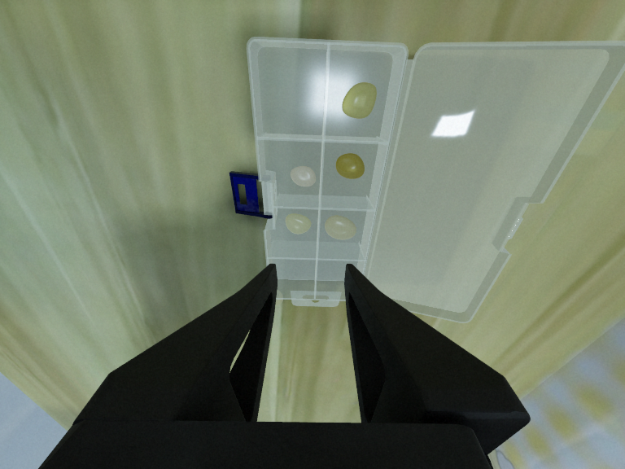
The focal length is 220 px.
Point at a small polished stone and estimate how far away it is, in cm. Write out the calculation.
Pixel: (347, 166)
Opposite edges: (336, 166), (364, 166)
Apparent span = 364 - 336 = 28 px
Actual span ≈ 1.5 cm
Depth = focal length * actual span / apparent span = 220 * 1.5 / 28 = 11.8 cm
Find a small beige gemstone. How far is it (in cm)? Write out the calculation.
Pixel: (332, 225)
Opposite edges: (325, 223), (355, 233)
Apparent span = sqrt((355 - 325)^2 + (233 - 223)^2) = 32 px
Actual span ≈ 2.0 cm
Depth = focal length * actual span / apparent span = 220 * 2.0 / 32 = 13.8 cm
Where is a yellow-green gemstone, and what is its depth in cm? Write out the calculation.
Pixel: (360, 94)
Opposite edges: (345, 95), (374, 104)
Apparent span = sqrt((374 - 345)^2 + (104 - 95)^2) = 30 px
Actual span ≈ 1.4 cm
Depth = focal length * actual span / apparent span = 220 * 1.4 / 30 = 10.3 cm
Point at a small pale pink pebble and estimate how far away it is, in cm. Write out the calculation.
Pixel: (305, 173)
Opposite edges: (290, 176), (315, 176)
Apparent span = 315 - 290 = 25 px
Actual span ≈ 1.4 cm
Depth = focal length * actual span / apparent span = 220 * 1.4 / 25 = 12.3 cm
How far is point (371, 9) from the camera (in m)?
0.095
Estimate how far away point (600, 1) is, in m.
0.093
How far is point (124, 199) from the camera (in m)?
0.139
